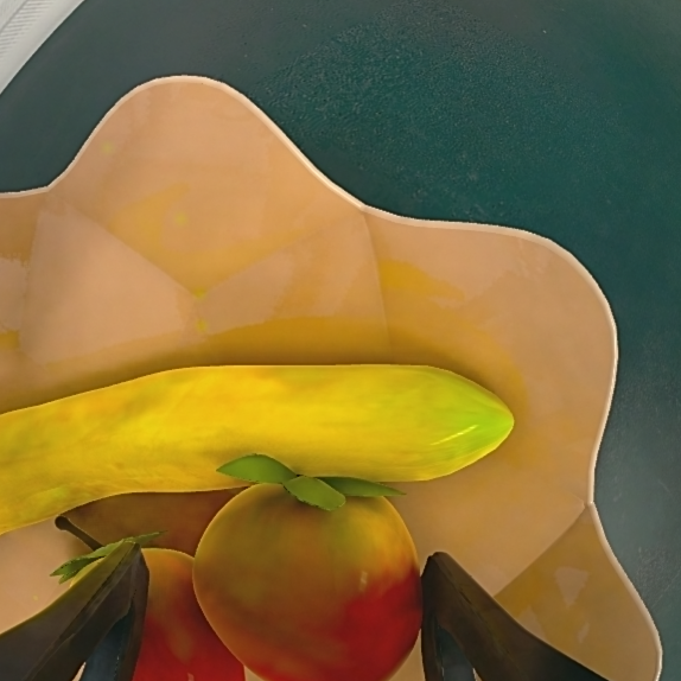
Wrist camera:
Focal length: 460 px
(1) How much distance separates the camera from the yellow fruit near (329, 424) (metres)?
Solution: 0.090 m
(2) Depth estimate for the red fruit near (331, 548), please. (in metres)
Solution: 0.081 m
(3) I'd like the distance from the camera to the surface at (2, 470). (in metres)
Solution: 0.096 m
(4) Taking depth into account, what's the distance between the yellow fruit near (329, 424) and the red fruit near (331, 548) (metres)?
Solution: 0.025 m
